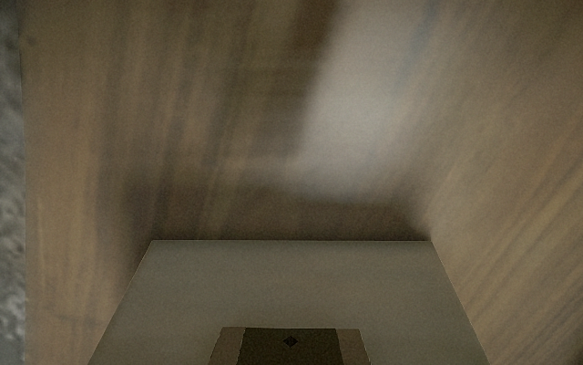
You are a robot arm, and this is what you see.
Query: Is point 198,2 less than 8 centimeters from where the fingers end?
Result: no
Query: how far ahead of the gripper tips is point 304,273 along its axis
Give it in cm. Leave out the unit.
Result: 5.0
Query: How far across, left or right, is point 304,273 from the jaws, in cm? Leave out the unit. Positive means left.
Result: -0.4
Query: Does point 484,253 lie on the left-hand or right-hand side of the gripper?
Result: right
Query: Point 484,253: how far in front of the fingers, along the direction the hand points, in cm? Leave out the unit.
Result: 7.0
